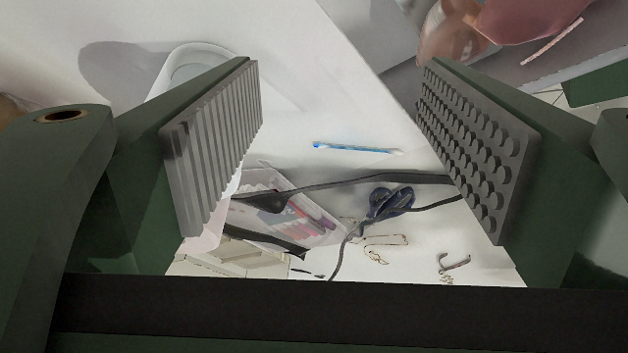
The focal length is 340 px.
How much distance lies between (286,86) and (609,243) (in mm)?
239

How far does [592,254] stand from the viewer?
1.72 inches

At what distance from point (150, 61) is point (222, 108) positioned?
0.706 ft

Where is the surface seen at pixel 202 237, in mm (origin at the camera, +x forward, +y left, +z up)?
(270, 87, -48)

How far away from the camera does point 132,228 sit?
4.9 cm

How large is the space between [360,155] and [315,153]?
43 mm

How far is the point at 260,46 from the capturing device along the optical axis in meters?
0.233

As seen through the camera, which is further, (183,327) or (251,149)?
(251,149)

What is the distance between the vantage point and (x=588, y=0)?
0.659 ft

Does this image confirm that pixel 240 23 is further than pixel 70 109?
Yes

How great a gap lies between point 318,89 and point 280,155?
99mm

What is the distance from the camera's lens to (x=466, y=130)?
0.245 feet

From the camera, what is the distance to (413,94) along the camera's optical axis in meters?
0.315

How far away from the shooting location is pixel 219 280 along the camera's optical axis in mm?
25

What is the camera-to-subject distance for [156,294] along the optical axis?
0.079 ft

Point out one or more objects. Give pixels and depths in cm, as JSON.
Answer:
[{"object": "blue cotton swab", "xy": [399, 151], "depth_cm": 30.9}, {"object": "dark grey cord", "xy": [341, 246], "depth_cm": 45.8}]

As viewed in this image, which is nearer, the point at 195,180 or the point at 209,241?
the point at 195,180

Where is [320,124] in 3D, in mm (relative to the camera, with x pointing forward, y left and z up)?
(294, -5, 45)
